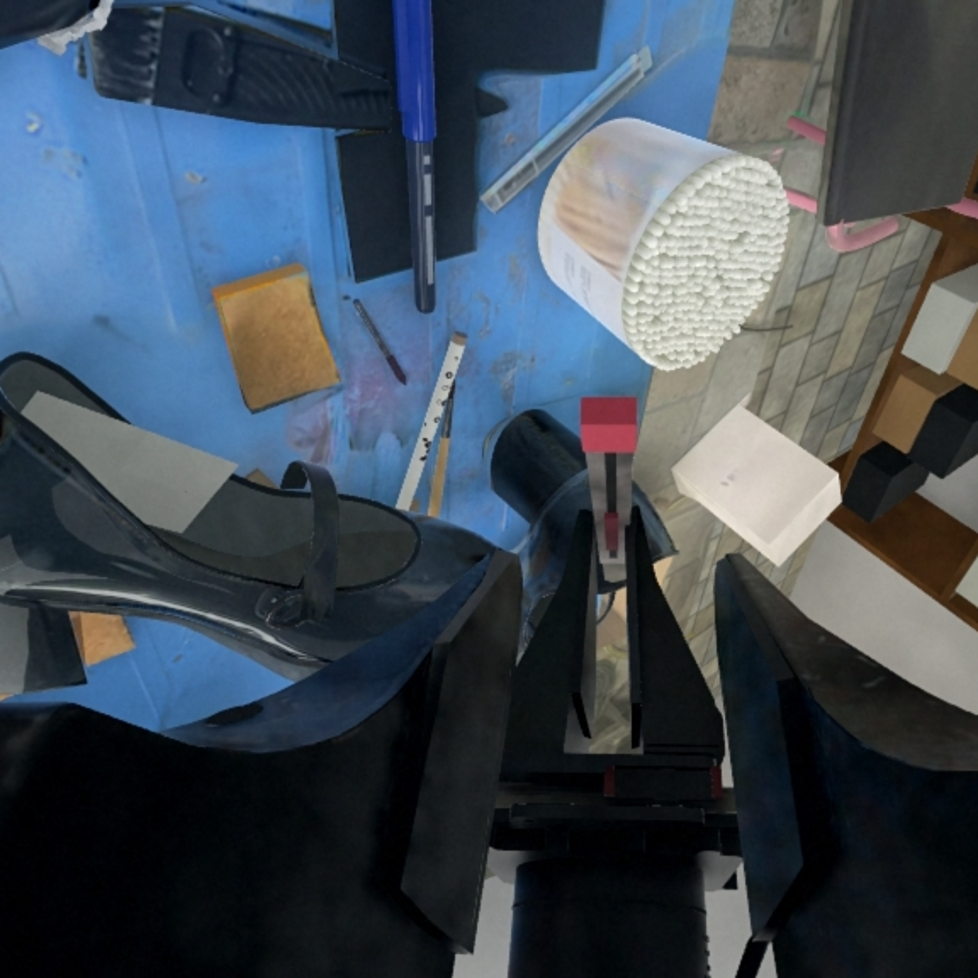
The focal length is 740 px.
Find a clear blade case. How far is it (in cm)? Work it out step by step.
Position in the image: (615, 92)
Edge pixels: (487, 207), (641, 62)
Apparent size = √((641 - 487)² + (207 - 62)²) = 212 px
True size ≈ 9.7 cm
Depth = focal length × true size / apparent size = 740 × 9.7 / 212 = 33.9 cm
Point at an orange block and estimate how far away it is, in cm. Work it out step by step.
Position in the image: (269, 348)
Edge pixels: (256, 275), (294, 398)
Apparent size = √((294 - 256)² + (398 - 275)²) = 129 px
True size ≈ 5.4 cm
Depth = focal length × true size / apparent size = 740 × 5.4 / 129 = 31.0 cm
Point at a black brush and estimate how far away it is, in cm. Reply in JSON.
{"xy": [141, 39], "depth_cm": 21.4}
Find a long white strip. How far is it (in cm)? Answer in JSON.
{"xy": [427, 432], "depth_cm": 37.8}
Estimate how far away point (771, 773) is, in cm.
9.2
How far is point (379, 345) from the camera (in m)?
0.333
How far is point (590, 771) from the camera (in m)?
0.193
